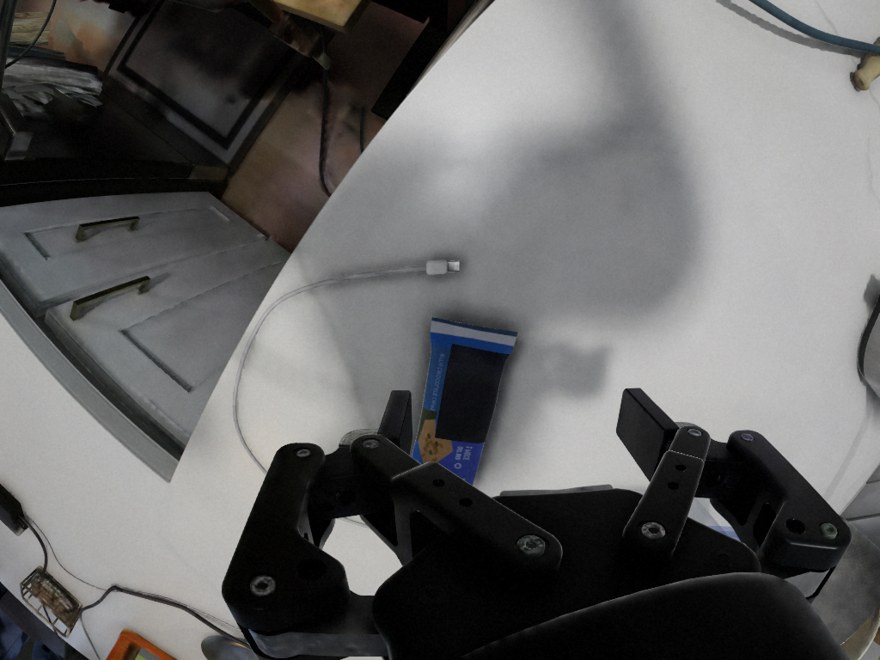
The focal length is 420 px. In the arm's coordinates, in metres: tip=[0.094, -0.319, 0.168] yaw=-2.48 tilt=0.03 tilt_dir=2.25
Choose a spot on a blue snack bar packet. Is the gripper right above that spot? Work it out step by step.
Blue snack bar packet: at (471, 349)
Spot straight below the gripper: (496, 342)
Error right in the picture ≈ -0.014 m
Error up in the picture ≈ -0.005 m
Picture right, in the arm's axes = (cos(yaw), sin(yaw)) = (cos(-2.48), sin(-2.48)) = (-0.789, -0.614)
Picture up, in the arm's axes = (-sin(yaw), cos(yaw)) = (0.614, -0.789)
Move = error right * picture right + error up * picture up = -0.014 * (-0.789, -0.614) + (-0.005) * (0.614, -0.789) = (0.008, 0.013) m
Target = tip + move = (0.094, -0.319) + (0.008, 0.013) = (0.102, -0.306) m
Distance to move = sqrt(0.008^2 + 0.013^2) = 0.015 m
Lined up (within 0.02 m)? 0.015 < 0.02, so yes
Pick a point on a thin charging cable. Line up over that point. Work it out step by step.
Thin charging cable: at (448, 265)
Spot straight below the gripper: (496, 342)
Error right in the picture ≈ -0.028 m
Error up in the picture ≈ 0.042 m
Picture right, in the arm's axes = (cos(yaw), sin(yaw)) = (cos(-2.48), sin(-2.48)) = (-0.789, -0.614)
Picture up, in the arm's axes = (-sin(yaw), cos(yaw)) = (0.614, -0.789)
Move = error right * picture right + error up * picture up = -0.028 * (-0.789, -0.614) + 0.042 * (0.614, -0.789) = (0.048, -0.016) m
Target = tip + move = (0.094, -0.319) + (0.048, -0.016) = (0.142, -0.335) m
Distance to move = sqrt(0.048^2 + (-0.016)^2) = 0.051 m
Lined up to begin with (within 0.02 m)? 0.051 >= 0.02, so no
